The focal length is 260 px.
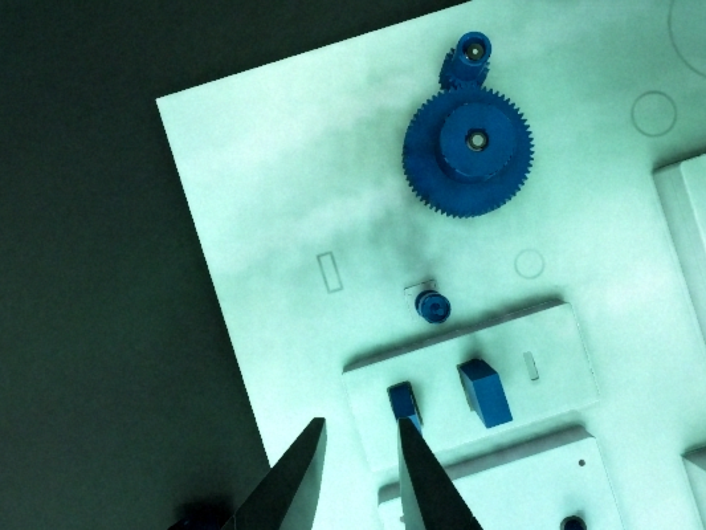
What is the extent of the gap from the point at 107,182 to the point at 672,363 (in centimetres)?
31.3

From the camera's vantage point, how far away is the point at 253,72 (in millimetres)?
142

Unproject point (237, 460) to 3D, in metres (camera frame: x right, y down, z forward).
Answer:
(-0.061, 0.105, 0.150)

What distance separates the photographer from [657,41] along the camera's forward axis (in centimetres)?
12.2

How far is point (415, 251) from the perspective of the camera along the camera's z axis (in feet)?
0.439

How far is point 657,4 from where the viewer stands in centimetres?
12.2

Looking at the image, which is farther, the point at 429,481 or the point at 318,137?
the point at 318,137

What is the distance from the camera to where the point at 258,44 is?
5.85 inches

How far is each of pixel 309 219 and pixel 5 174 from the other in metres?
0.167

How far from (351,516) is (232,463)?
0.069 metres

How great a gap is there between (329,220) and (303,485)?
10.5 centimetres

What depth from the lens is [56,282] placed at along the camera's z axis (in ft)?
0.521

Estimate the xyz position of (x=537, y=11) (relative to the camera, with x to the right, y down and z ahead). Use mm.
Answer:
(96, -131, 128)

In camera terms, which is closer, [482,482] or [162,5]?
[482,482]

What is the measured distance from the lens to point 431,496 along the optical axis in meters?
0.058

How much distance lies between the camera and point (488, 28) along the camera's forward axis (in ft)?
0.428

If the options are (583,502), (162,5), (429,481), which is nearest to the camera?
(429,481)
